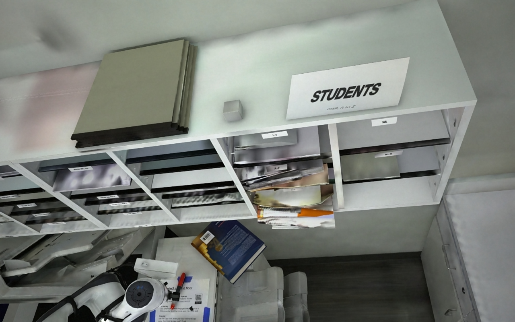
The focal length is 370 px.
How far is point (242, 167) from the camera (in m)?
0.868
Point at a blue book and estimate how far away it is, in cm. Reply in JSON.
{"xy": [227, 256], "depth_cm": 141.0}
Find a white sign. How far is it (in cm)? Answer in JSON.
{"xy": [308, 87], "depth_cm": 68.8}
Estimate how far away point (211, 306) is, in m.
1.367
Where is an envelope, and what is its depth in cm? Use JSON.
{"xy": [303, 180], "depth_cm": 89.5}
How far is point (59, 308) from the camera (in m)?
0.869
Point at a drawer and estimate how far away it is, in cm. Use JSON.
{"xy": [453, 265], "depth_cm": 151.3}
